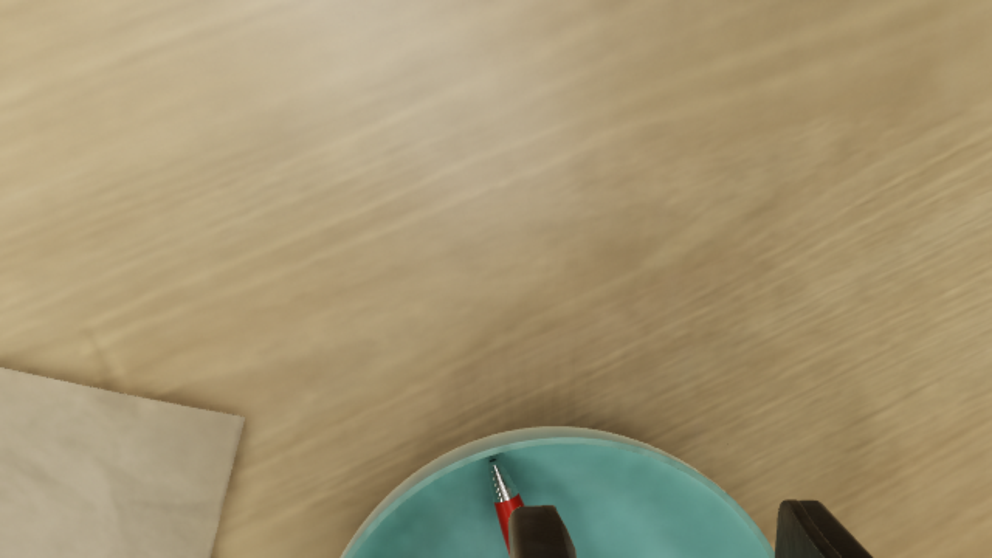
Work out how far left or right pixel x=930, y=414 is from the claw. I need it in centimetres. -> 16.6 centimetres to the right.
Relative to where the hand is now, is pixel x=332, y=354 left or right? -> Left.
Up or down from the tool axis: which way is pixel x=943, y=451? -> Down.
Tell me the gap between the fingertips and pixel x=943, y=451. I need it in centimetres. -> 31.5 centimetres.
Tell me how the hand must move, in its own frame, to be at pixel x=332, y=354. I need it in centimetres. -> 7.9 centimetres to the left, 2.5 centimetres down and 23.3 centimetres forward.
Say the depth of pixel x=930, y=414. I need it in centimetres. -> 43.1 centimetres.
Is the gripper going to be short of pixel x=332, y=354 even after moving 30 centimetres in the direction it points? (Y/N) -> N.
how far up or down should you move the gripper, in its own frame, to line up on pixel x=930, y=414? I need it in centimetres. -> 5.8 centimetres down.
